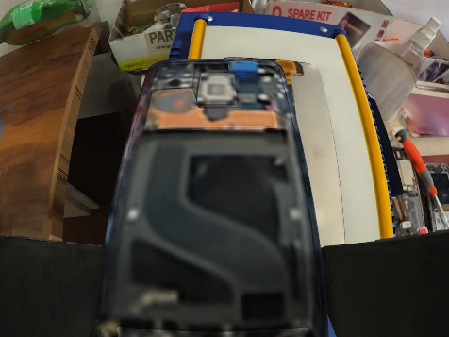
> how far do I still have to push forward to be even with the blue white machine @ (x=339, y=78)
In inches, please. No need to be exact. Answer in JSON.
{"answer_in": 5}
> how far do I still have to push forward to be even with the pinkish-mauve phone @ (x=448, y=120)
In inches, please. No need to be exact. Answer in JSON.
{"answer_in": 10}
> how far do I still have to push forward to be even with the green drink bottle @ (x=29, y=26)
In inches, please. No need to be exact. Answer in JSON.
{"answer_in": 9}
